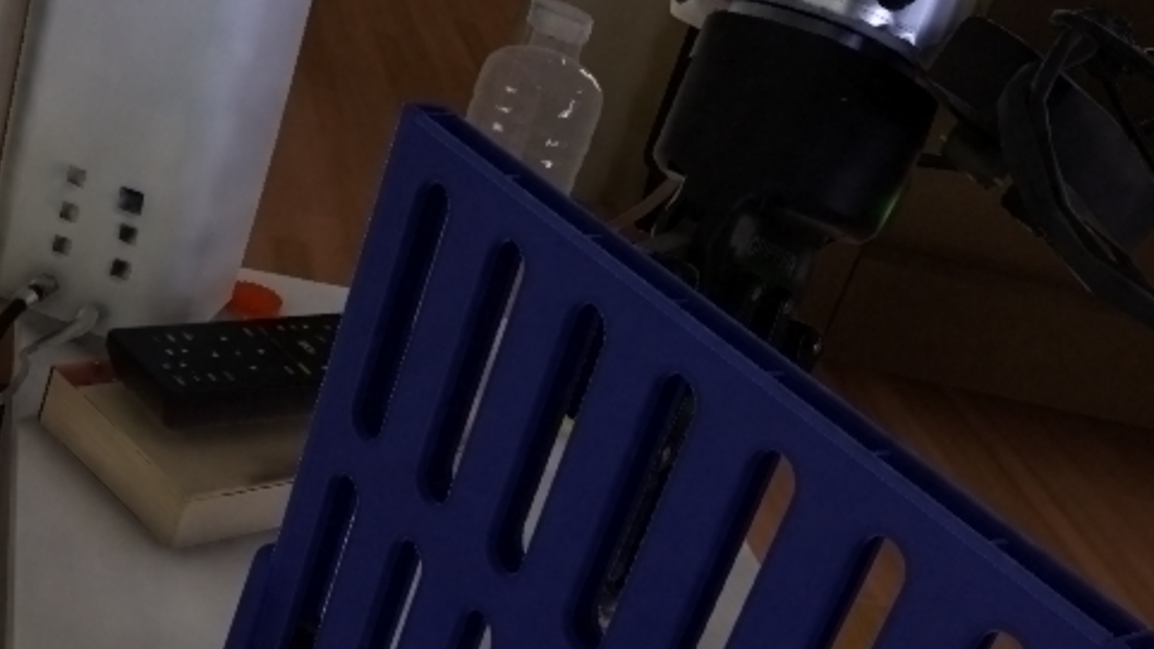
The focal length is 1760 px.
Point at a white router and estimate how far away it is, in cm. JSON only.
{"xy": [202, 92], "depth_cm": 76.3}
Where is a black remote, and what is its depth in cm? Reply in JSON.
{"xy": [286, 367], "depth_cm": 76.4}
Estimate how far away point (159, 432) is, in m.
0.73
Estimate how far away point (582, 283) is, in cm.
44.1
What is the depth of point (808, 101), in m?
0.52
